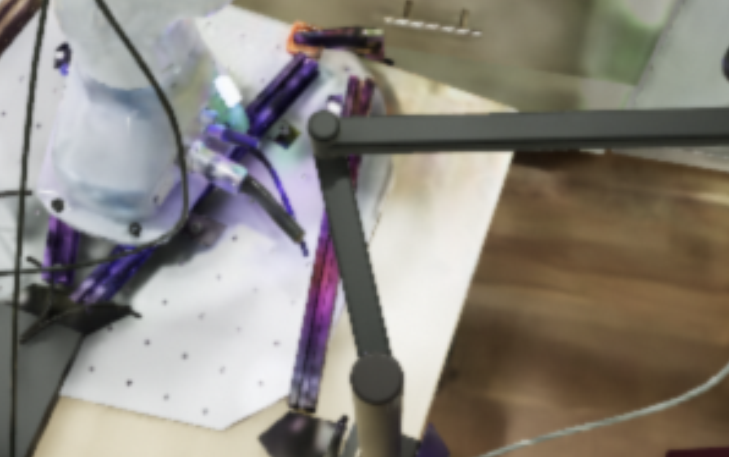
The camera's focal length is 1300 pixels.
> what is distance of the spot at column 617, row 233 to the camera
[feet] Number only.
7.3
> I want to know how far the spot at column 245, row 59 is from the camera. [feet] Number only.
4.4
> I want to know how far the spot at column 561, row 226 is from the camera. [feet] Number only.
7.3
> What distance separates the spot at column 676, row 443 from the camera in feet? Number only.
7.0
> Which lies at the greater depth: the spot at column 492, row 128 or the spot at column 20, row 348?
spot at column 20, row 348
